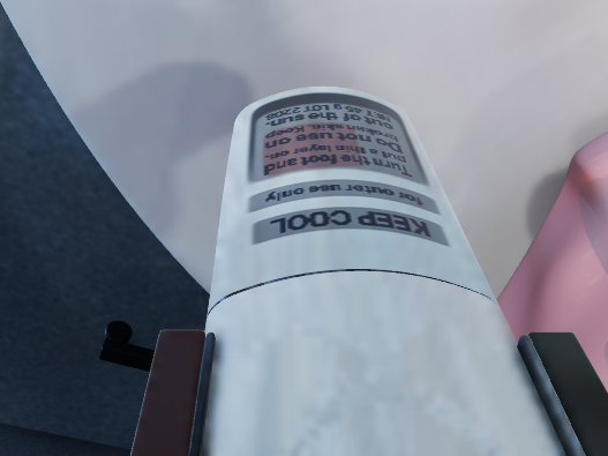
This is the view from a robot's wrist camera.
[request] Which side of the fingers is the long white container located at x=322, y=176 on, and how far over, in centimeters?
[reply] left 0.4 centimetres
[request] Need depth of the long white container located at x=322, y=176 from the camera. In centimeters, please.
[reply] roughly 11.2 centimetres
